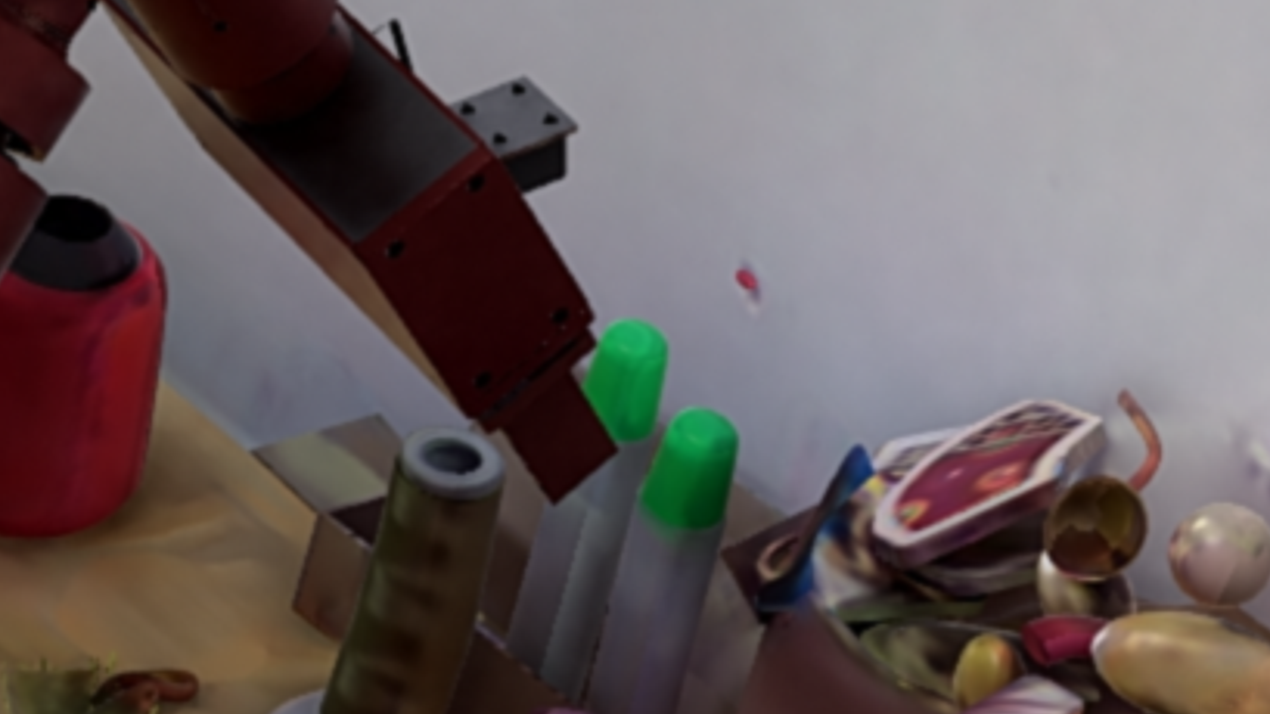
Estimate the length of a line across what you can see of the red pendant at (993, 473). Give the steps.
True span ~ 7.3 cm
Endpoints: (873, 534), (1101, 420)
Span in pixels = sqrt((1101 - 873)**2 + (534 - 420)**2) = 255 px
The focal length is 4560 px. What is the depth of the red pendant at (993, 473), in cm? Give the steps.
Depth = focal length * true span / span in pixels = 4560 * 7.3 / 255 = 130.5 cm
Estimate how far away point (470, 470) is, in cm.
131.7
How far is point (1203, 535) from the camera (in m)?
1.25
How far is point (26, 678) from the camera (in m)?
1.35
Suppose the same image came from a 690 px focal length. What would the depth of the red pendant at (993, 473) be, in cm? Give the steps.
Depth = focal length * true span / span in pixels = 690 * 7.3 / 255 = 19.8 cm
